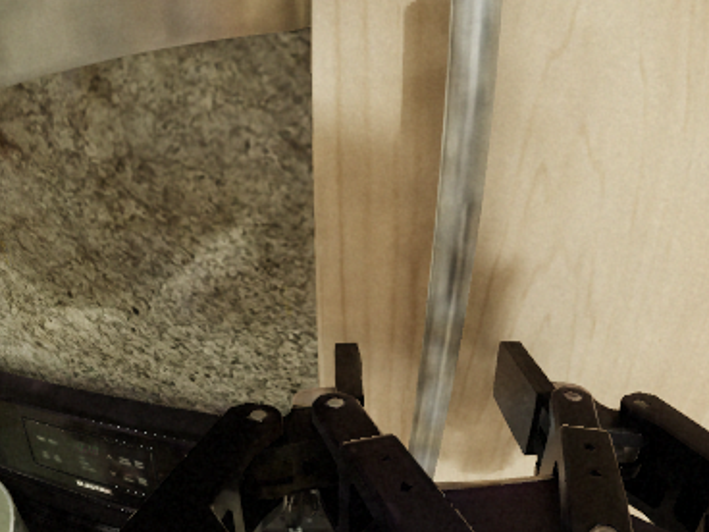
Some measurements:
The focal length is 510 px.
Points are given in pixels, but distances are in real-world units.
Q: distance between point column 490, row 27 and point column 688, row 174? About 9.0 cm.
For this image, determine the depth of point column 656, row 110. About 13.0 cm.
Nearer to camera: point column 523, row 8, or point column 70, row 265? Point column 523, row 8.
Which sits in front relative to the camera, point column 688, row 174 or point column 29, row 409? Point column 688, row 174.
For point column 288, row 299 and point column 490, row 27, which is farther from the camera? Point column 288, row 299.
